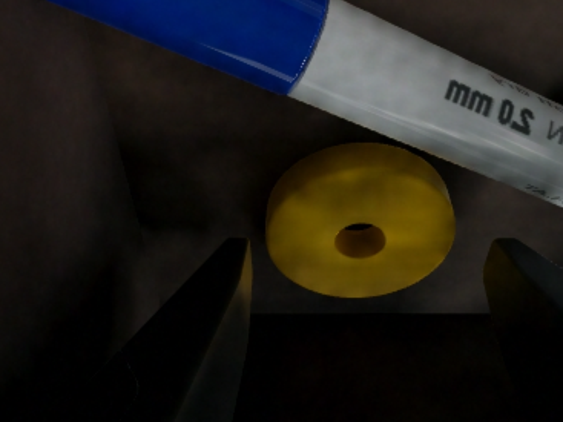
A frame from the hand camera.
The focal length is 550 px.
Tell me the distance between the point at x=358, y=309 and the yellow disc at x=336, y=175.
approx. 5.0 centimetres
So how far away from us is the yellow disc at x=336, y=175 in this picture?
approx. 9.4 centimetres
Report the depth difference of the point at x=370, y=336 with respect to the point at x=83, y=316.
approx. 4.4 centimetres
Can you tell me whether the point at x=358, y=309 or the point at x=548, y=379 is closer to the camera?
the point at x=548, y=379
